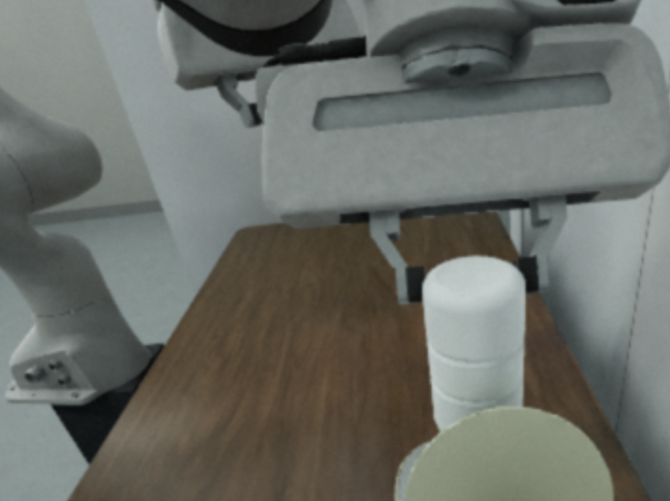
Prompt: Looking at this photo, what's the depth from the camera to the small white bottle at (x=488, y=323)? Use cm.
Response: 22.7

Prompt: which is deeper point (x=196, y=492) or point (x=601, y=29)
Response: point (x=196, y=492)

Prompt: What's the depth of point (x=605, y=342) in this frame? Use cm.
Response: 74.3

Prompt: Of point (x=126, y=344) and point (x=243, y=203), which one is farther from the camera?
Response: point (x=243, y=203)

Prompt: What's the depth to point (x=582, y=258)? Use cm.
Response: 82.1

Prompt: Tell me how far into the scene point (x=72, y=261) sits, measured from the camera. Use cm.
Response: 83.7

